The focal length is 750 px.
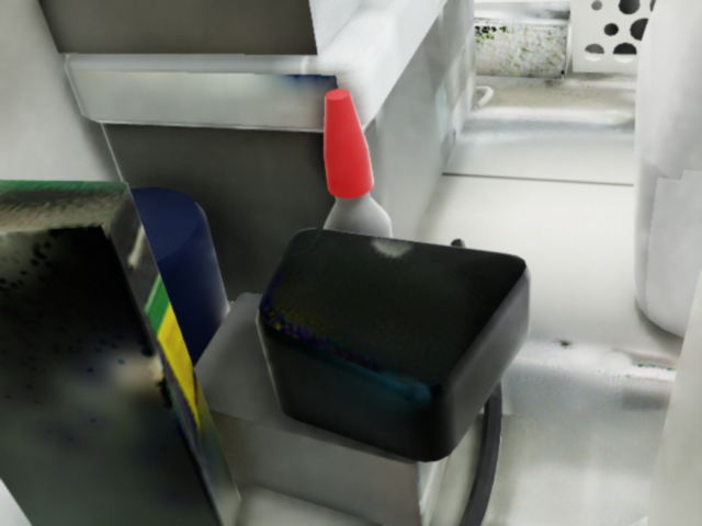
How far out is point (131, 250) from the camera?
7.02 inches

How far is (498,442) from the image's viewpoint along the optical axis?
25.4cm

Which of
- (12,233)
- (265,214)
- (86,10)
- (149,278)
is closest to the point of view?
(12,233)

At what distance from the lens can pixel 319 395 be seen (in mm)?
217

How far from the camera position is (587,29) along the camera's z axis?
1.517ft

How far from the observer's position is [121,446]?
212 mm

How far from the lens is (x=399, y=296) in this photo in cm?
22.0

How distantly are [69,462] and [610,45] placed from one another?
39.6cm

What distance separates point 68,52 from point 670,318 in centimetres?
24.8

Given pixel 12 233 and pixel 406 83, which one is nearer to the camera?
pixel 12 233

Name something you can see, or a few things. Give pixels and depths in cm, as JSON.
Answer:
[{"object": "glue bottle", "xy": [353, 171], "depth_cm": 24.6}, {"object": "cable", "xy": [477, 518], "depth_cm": 23.1}, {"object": "black container", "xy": [410, 319], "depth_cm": 21.4}, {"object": "white perforated basket", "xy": [590, 33], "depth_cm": 46.4}]

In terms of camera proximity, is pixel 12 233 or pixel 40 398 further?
pixel 40 398

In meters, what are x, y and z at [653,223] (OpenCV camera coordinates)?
(0.108, -0.014, 0.268)

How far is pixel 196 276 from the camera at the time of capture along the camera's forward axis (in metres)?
0.268

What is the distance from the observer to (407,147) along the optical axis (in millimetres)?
332

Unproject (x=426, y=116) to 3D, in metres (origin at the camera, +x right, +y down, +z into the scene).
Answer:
(0.036, -0.070, 0.357)

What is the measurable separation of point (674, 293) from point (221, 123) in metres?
0.177

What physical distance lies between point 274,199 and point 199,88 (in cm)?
5.2
